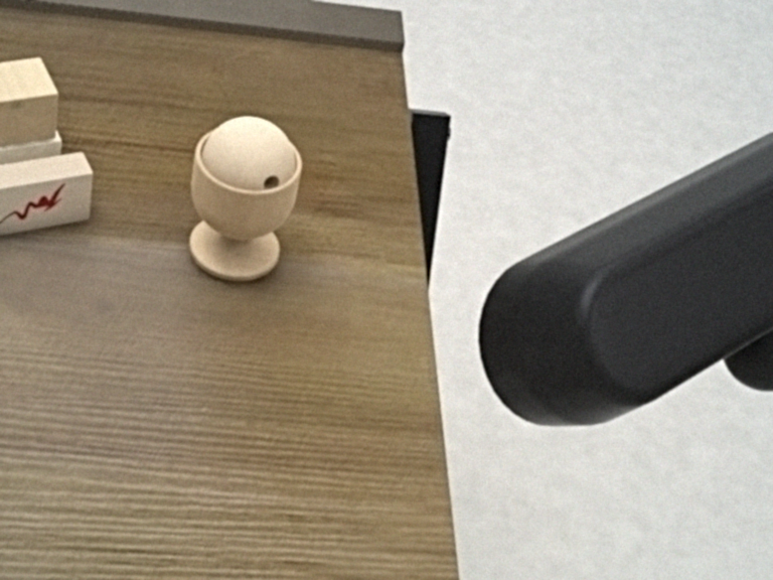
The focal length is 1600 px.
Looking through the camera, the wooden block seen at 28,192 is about 726 mm away.
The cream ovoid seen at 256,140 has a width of 40 mm.
